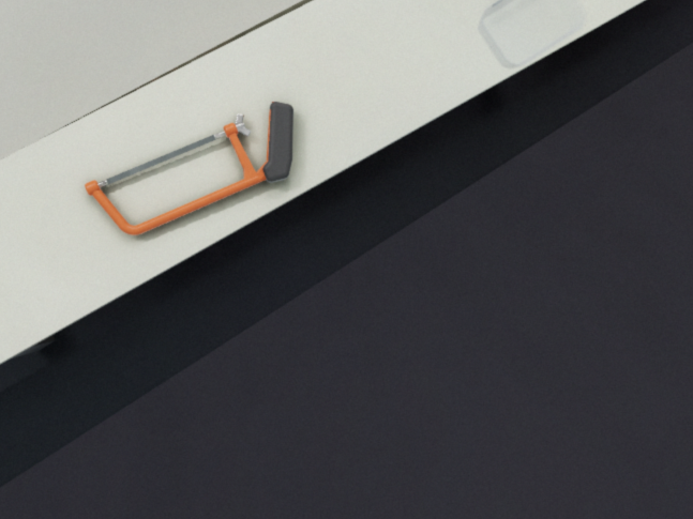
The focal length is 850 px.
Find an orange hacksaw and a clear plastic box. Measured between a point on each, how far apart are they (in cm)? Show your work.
Orange hacksaw: at (276, 147), depth ≈ 98.6 cm
Clear plastic box: at (517, 20), depth ≈ 104.7 cm
Gap in the image plane ≈ 33.0 cm
Depth gap = 104.7 − 98.6 = 6.1 cm
Straight-line distance = √(gap in the image plane² + depth gap²) = √(33.0² + 6.1²) = 33.6 cm
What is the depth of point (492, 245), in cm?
182.1
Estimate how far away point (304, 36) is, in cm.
103.6
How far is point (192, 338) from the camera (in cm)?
168.0
